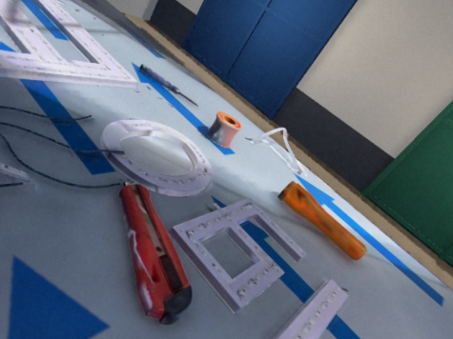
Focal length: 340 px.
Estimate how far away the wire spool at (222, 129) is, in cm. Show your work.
Real span ≈ 3.8 cm
Edges: (213, 123), (234, 137)
Apparent span = sqrt((234 - 213)^2 + (137 - 123)^2) = 25 px
Depth = focal length * real span / apparent span = 340 * 3.8 / 25 = 51.7 cm
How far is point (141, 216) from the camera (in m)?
0.309
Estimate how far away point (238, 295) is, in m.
0.295
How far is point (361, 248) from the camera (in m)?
0.441
